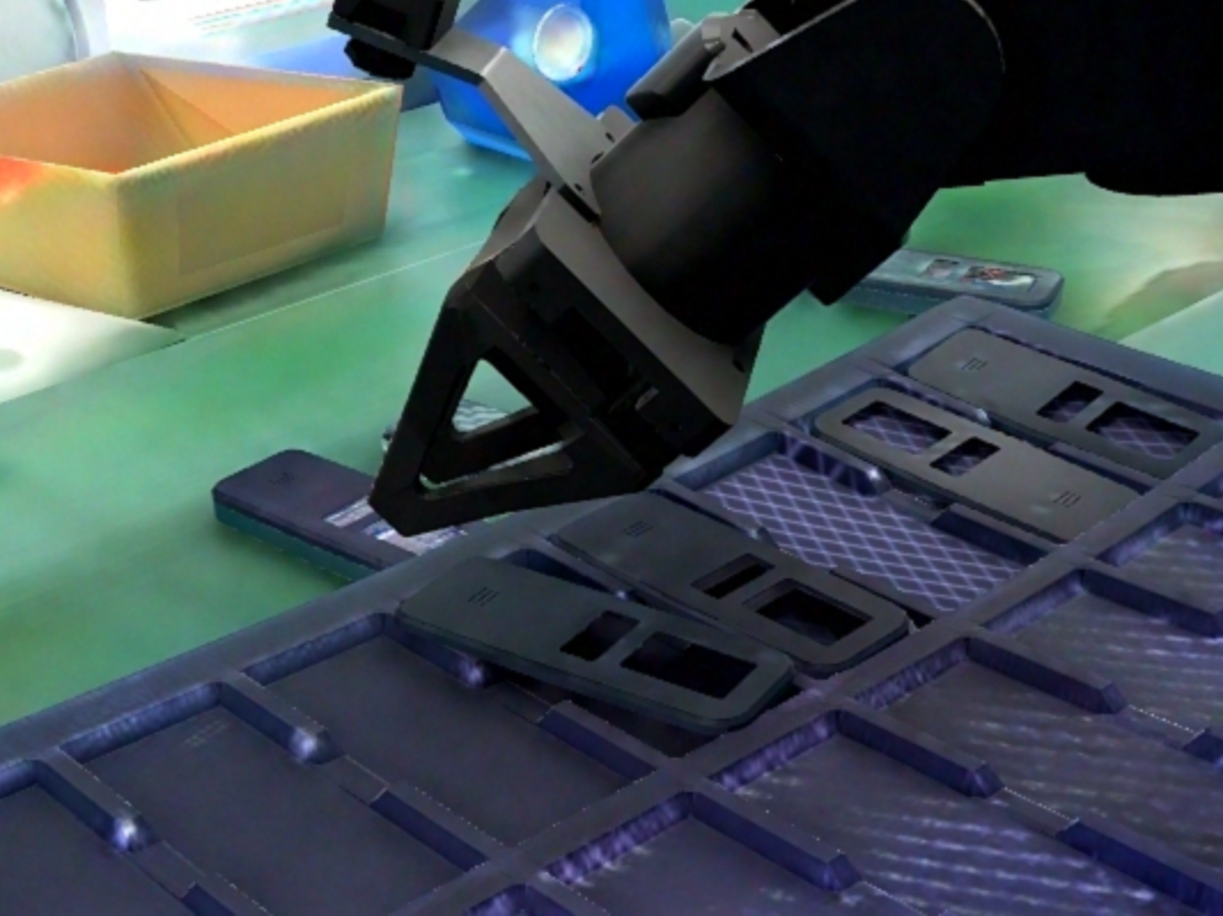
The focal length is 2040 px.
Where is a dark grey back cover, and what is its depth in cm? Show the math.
Pixel: (1015, 370)
Opposite edges: (922, 355), (1197, 457)
Apparent span = √((1197 - 922)² + (457 - 355)²) = 293 px
True span ≈ 11.0 cm
Distance = focal length × true span / apparent span = 2040 × 11.0 / 293 = 76.6 cm
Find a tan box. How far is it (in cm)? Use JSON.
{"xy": [69, 161], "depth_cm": 114.5}
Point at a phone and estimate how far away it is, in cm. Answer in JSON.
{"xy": [315, 554], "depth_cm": 73.6}
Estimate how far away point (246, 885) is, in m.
0.500
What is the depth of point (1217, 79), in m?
0.427
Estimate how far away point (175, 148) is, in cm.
118.7
